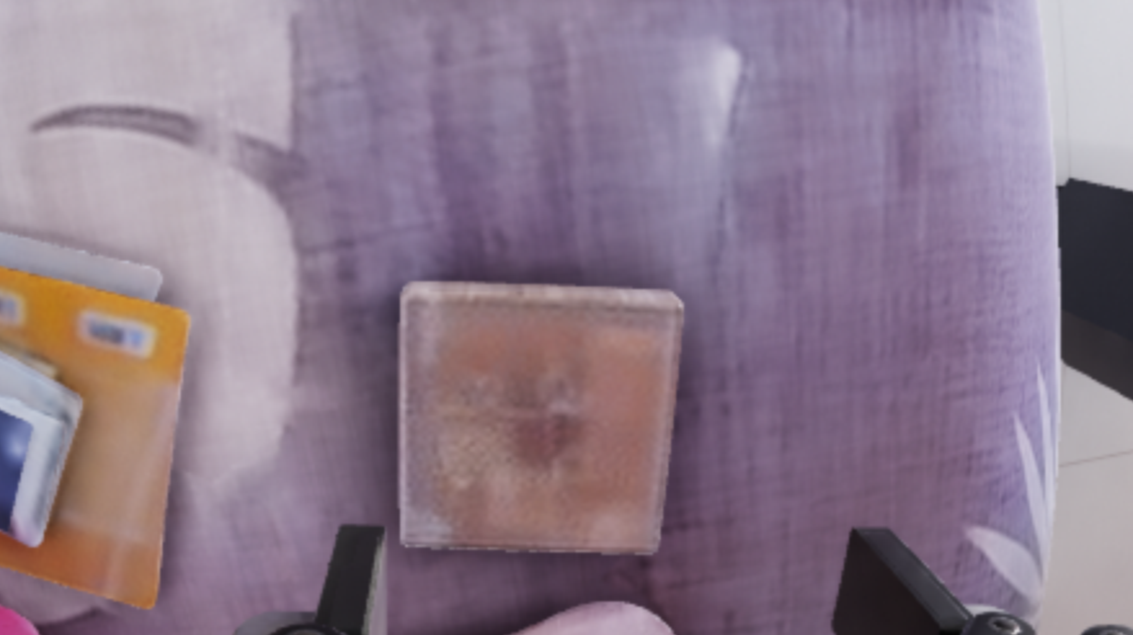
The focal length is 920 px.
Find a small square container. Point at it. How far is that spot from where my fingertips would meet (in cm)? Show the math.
Where the fingertips would meet: pixel (612, 544), depth ≈ 17.4 cm
Small square container: pixel (504, 401), depth ≈ 22.2 cm
Forward = object depth − fingertip depth = 22.2 − 17.4 = 4.8 cm
Right of the fingertips ≈ -1.8 cm
Down from the fingertips ≈ -2.9 cm
Distance = √(forward² + right² + down²) = √(4.8² + (-1.8)² + (-2.9)²) = 5.9 cm
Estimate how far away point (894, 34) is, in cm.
20.3
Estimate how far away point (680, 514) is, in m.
0.248
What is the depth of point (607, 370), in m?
0.218
